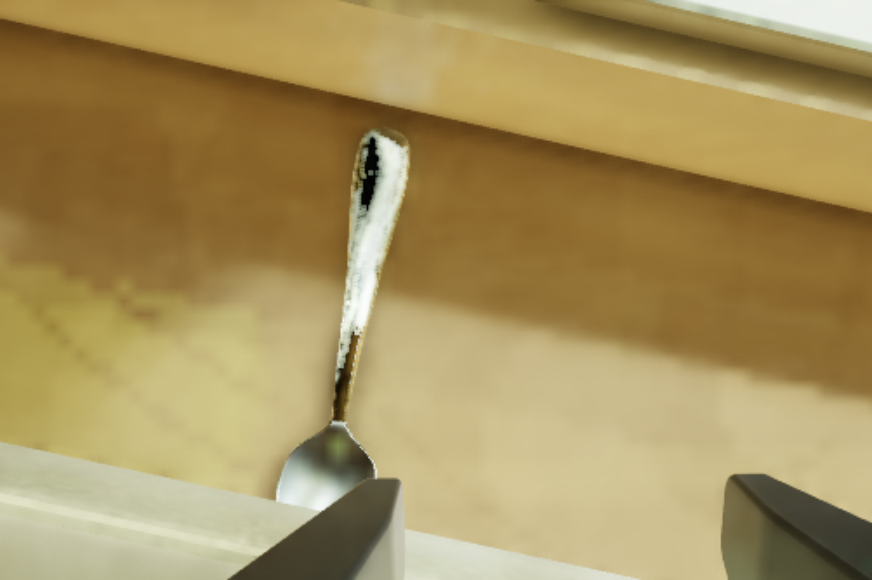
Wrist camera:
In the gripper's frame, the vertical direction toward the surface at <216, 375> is down.
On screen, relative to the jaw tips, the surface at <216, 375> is higher.
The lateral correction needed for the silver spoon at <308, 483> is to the left.
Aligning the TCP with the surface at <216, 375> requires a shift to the left.
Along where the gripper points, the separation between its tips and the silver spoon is 22.6 centimeters.
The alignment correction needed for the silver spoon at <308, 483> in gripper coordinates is 7.1 centimeters left and 11.1 centimeters down.
